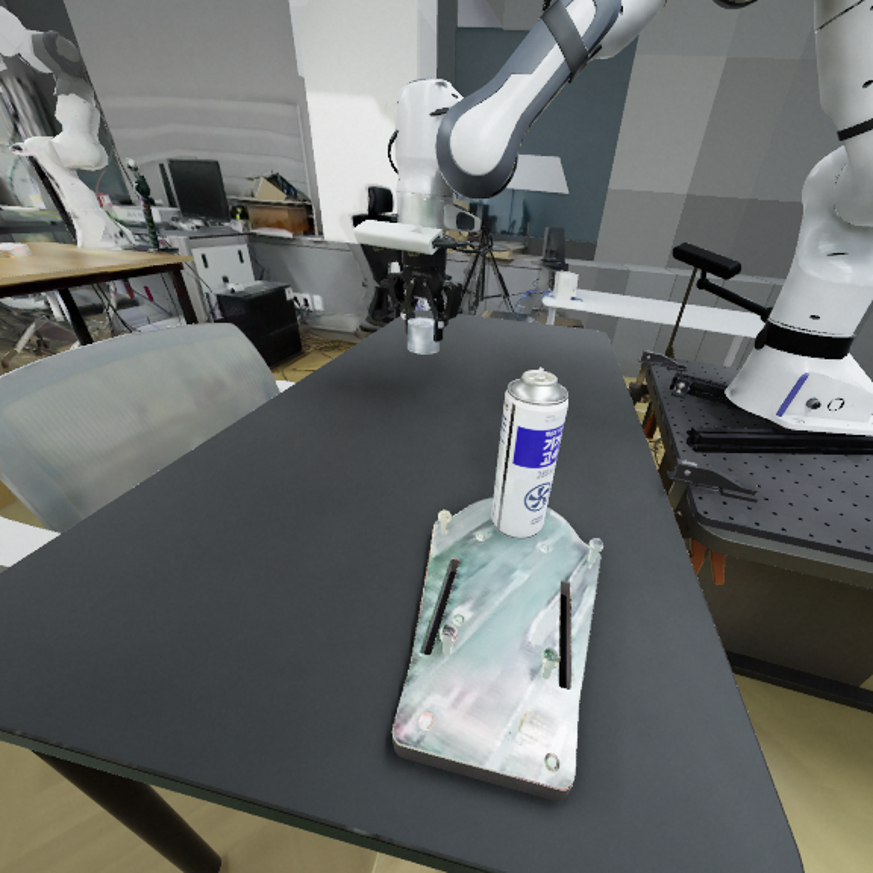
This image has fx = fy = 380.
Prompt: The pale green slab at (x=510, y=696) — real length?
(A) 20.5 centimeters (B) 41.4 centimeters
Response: (A)

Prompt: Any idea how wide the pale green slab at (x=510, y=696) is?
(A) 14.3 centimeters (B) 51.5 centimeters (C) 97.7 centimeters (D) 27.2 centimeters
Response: (A)

